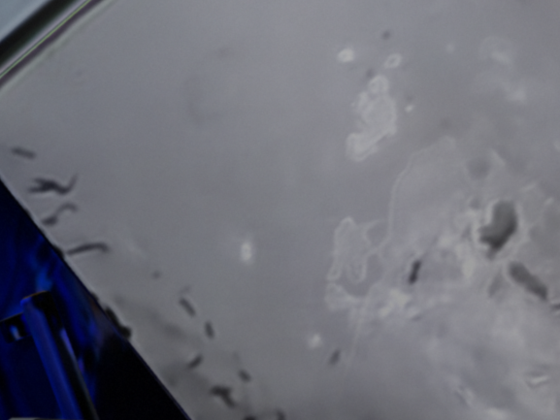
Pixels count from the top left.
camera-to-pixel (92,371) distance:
0.255 m
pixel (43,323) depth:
0.192 m
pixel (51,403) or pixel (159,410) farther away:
Pixel (159,410)
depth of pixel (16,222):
0.239 m
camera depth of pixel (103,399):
0.254 m
